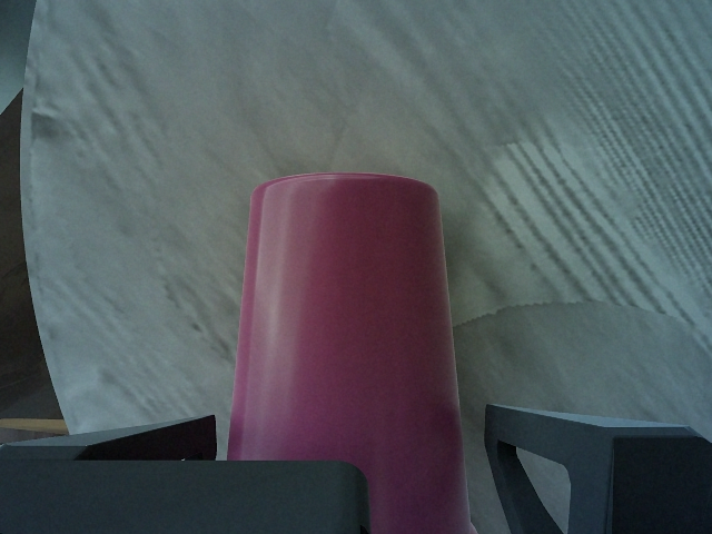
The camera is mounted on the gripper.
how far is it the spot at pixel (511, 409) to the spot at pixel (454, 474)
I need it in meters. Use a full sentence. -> The direct distance between the spot at pixel (511, 409) and the spot at pixel (454, 474) works out to 0.025 metres.
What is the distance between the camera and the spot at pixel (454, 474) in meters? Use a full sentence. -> The distance from the camera to the spot at pixel (454, 474) is 0.147 metres.
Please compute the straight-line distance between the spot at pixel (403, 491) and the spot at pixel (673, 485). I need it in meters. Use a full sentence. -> In the real scene, the spot at pixel (403, 491) and the spot at pixel (673, 485) are separated by 0.064 metres, point to point.
